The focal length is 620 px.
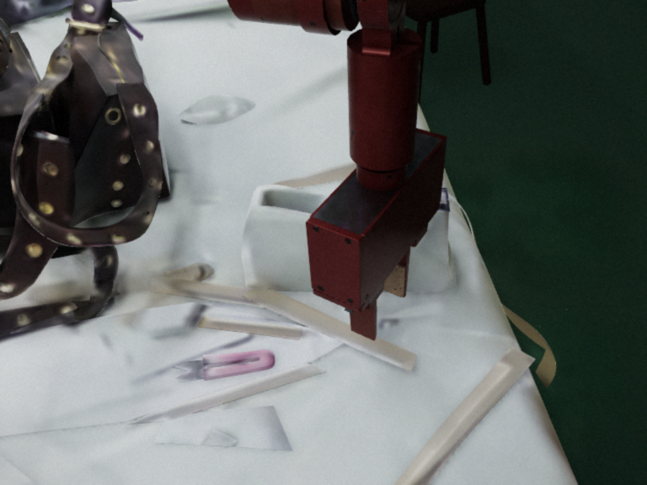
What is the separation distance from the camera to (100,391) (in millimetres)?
580

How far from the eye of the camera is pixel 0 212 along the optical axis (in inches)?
29.41

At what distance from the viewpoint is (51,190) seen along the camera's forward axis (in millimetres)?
595

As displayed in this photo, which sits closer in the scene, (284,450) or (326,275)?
(326,275)

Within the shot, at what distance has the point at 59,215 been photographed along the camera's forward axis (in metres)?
0.597

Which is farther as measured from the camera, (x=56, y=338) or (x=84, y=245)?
(x=56, y=338)

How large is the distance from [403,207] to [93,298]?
0.377 meters

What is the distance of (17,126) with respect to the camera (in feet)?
2.162

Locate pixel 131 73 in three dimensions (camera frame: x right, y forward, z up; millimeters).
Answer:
(-212, 679, 187)

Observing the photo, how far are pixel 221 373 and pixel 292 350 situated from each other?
0.235ft

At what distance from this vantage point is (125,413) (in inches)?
22.11

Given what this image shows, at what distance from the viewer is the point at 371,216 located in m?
0.421

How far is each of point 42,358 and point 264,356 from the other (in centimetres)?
22.4

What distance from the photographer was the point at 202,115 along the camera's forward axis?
0.932 metres

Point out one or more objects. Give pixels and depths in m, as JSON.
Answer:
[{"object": "pale leaf-shaped scrap", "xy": [205, 108], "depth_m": 0.943}, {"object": "pink thread snips", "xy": [195, 371], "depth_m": 0.588}, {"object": "flat translucent sheet", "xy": [211, 425], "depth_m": 0.548}, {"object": "tan strip", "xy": [293, 308], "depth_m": 0.642}, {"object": "brown studded bag", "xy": [76, 77], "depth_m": 0.706}]

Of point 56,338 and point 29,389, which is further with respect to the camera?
point 56,338

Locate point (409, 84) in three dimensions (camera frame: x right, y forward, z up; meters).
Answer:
(0.054, 0.385, 0.099)

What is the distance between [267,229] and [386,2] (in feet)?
1.056
